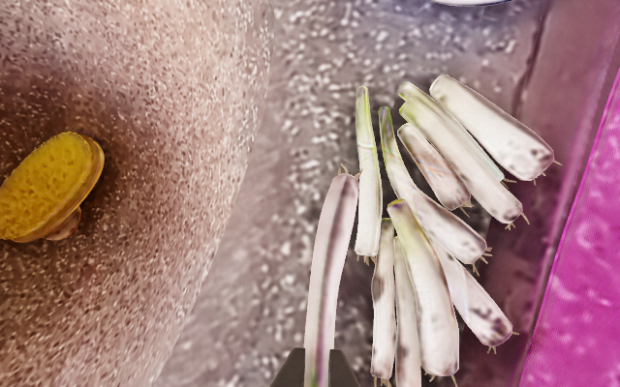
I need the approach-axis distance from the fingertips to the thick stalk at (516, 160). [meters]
About 0.078 meters.

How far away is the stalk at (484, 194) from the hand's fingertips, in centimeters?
roughly 9.7 centimeters

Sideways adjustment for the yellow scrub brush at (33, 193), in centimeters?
Approximately 27.6 centimeters to the left.

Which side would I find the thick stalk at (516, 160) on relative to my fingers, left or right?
Going by the photo, right.

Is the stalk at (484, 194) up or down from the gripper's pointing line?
In the end effector's frame, pointing straight at the stalk at (484, 194) requires the gripper to move up.

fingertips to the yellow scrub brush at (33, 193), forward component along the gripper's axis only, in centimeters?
The yellow scrub brush at (33, 193) is 26.4 centimeters ahead.

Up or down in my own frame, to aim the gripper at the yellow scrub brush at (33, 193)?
To aim directly at the yellow scrub brush at (33, 193), the end effector must shift, in its own frame, down.

